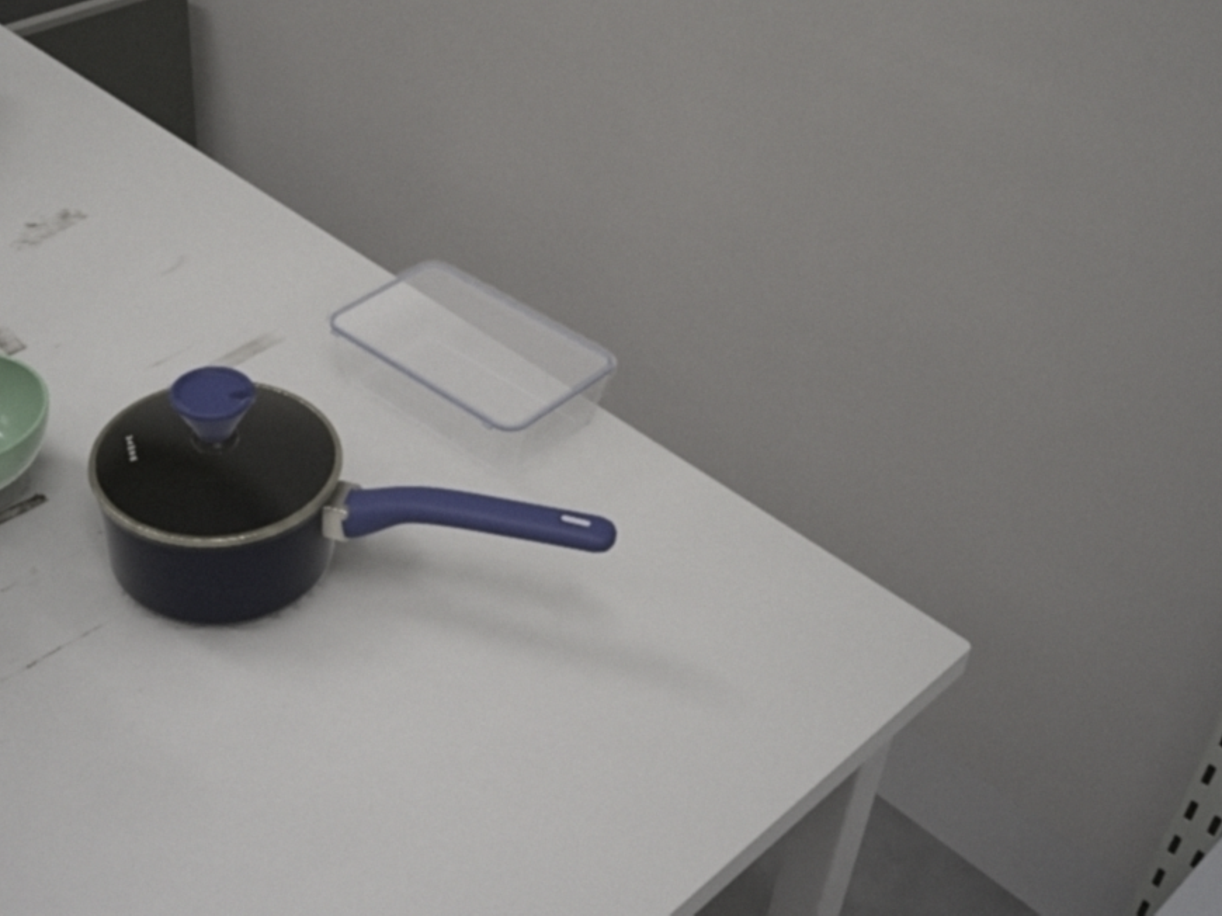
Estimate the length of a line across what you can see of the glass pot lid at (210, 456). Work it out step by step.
Actual size ≈ 11.5 cm
Edges: (171, 386), (258, 539)
Size in the image = √((258 − 171)² + (539 − 386)²) = 176 px
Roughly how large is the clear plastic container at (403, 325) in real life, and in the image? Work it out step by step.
Actual size ≈ 20.7 cm
Edges: (356, 295), (581, 429)
Size in the image = √((581 − 356)² + (429 − 295)²) = 262 px
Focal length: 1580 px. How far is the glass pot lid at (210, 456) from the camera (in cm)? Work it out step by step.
Distance from the camera = focal length × actual size ÷ size in the image = 1580 × 11.5 ÷ 176 = 103.2 cm
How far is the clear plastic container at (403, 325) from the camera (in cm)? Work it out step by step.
Distance from the camera = focal length × actual size ÷ size in the image = 1580 × 20.7 ÷ 262 = 124.8 cm
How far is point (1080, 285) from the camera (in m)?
1.417
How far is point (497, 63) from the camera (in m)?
1.900
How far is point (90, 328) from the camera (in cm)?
132.1
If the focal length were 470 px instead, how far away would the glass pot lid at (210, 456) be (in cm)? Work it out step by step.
Distance from the camera = focal length × actual size ÷ size in the image = 470 × 11.5 ÷ 176 = 30.7 cm
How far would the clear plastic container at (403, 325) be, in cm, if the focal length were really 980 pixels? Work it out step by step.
Distance from the camera = focal length × actual size ÷ size in the image = 980 × 20.7 ÷ 262 = 77.4 cm
